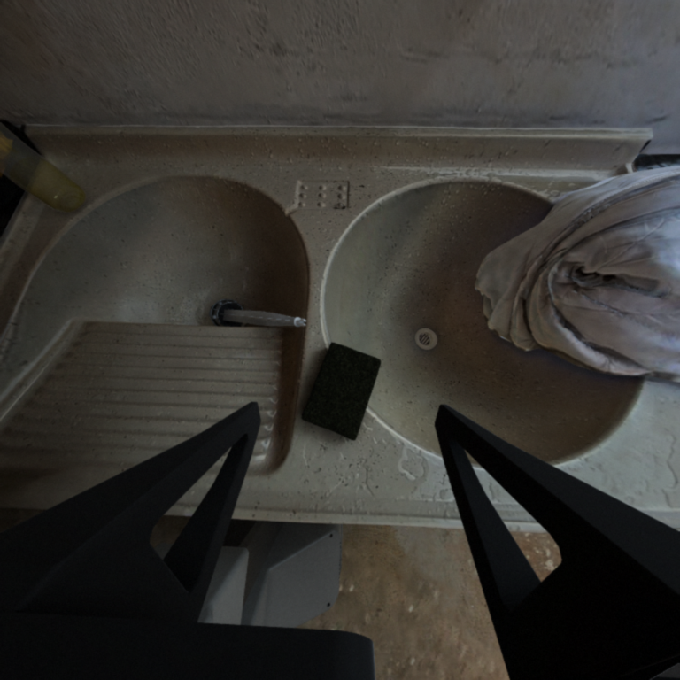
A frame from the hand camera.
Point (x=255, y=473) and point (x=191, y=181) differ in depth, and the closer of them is point (x=255, y=473).
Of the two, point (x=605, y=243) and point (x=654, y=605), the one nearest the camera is point (x=654, y=605).
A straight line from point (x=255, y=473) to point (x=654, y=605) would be 330 mm long.
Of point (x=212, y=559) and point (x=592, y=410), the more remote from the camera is point (x=592, y=410).
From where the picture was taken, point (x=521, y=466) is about 60 mm away.
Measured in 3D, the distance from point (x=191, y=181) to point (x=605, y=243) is 650 mm.
